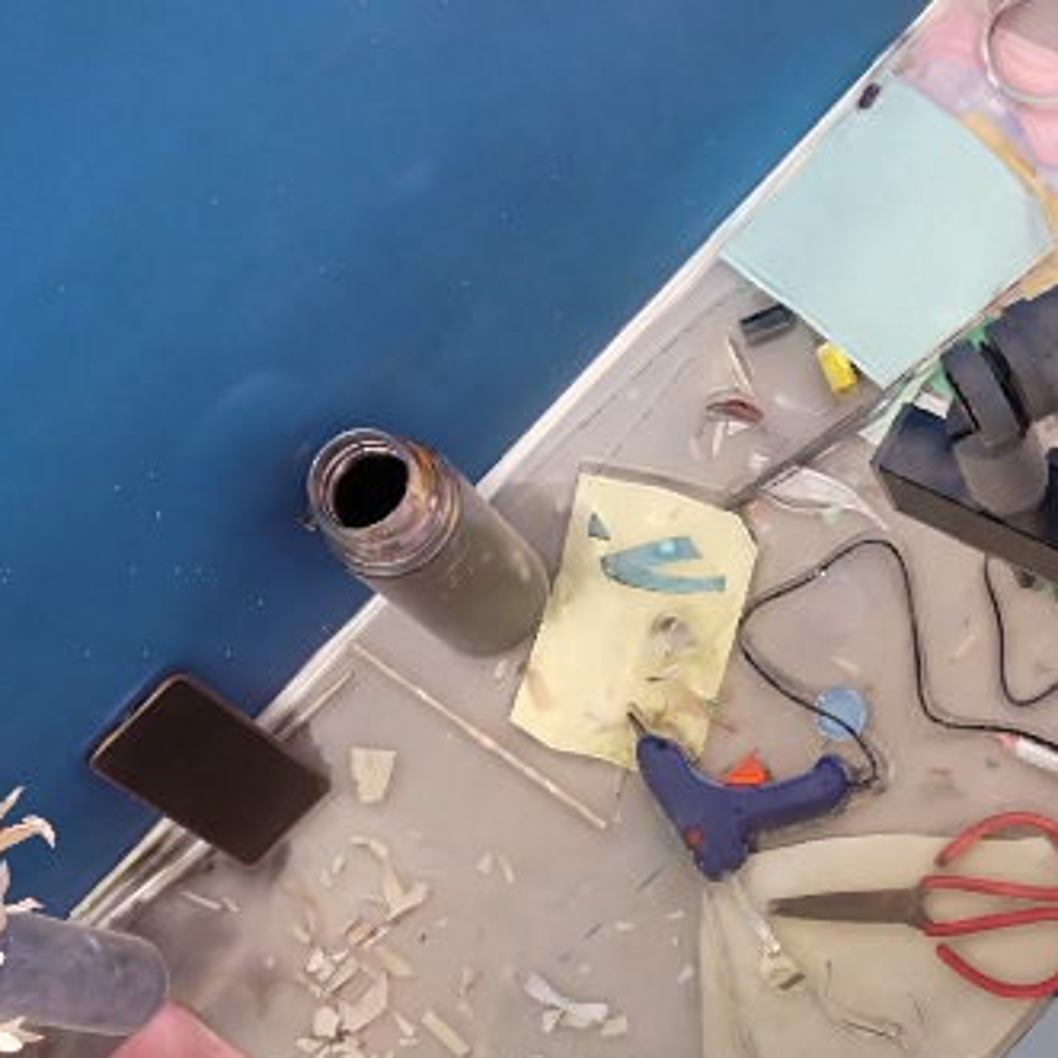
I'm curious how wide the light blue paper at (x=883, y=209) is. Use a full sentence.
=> The light blue paper at (x=883, y=209) has a width of 0.16 meters.
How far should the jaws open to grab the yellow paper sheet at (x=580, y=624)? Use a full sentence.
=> The real-world width of the yellow paper sheet at (x=580, y=624) is close to 0.12 meters.
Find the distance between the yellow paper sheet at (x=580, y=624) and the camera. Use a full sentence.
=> From where the picture was taken, the yellow paper sheet at (x=580, y=624) is about 1.33 meters away.
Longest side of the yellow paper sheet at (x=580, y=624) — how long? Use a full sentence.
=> The object referred to as the yellow paper sheet at (x=580, y=624) is roughly 0.18 meters long.
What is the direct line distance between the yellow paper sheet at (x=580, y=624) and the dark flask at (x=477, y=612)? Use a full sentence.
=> In the real scene, the yellow paper sheet at (x=580, y=624) and the dark flask at (x=477, y=612) are separated by 0.10 meters, point to point.
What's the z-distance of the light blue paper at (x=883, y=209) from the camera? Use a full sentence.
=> Measured from the camera, the light blue paper at (x=883, y=209) is 1.36 meters away.
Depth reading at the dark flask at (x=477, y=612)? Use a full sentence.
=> The range from the camera to the dark flask at (x=477, y=612) is 1.24 meters.
